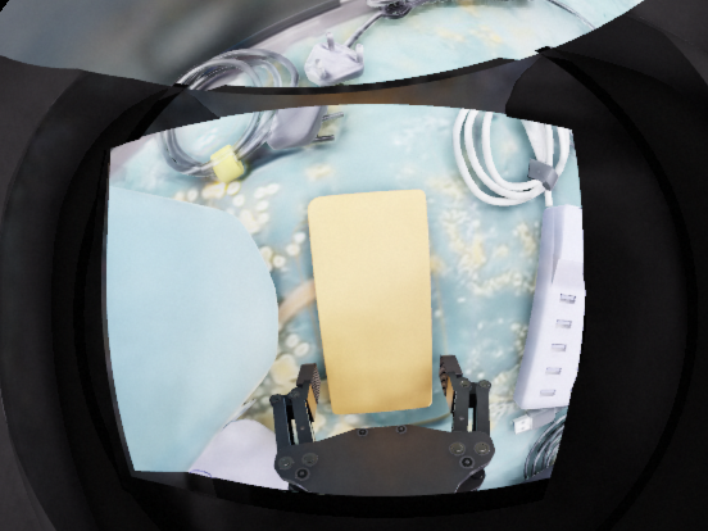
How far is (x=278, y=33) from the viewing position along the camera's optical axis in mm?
187

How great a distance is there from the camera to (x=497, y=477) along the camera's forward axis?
0.194m

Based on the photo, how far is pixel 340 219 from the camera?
17.9 centimetres

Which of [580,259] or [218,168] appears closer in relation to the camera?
[580,259]

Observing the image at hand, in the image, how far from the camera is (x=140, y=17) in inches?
4.58

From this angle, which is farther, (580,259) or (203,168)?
(203,168)

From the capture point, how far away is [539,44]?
174 mm

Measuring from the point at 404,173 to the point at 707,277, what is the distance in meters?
0.188

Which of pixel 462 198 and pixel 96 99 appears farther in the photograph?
pixel 462 198

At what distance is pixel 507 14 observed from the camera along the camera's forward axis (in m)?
0.174

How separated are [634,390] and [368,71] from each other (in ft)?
0.727

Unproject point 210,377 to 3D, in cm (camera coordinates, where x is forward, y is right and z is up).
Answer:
(9.3, -4.8, -3.7)

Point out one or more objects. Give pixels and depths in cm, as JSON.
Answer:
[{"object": "yellow rectangular slab", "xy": [349, 264], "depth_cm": 18.0}, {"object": "white cable coil", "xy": [543, 141], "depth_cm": 16.3}, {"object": "wound power cord", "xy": [332, 72], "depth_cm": 17.0}]

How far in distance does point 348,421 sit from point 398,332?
7.6 centimetres

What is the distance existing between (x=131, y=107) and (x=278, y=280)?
0.615 feet

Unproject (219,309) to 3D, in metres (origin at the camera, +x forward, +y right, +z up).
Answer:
(0.106, -0.049, -0.015)

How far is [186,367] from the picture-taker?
79 millimetres

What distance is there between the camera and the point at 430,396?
0.182 metres
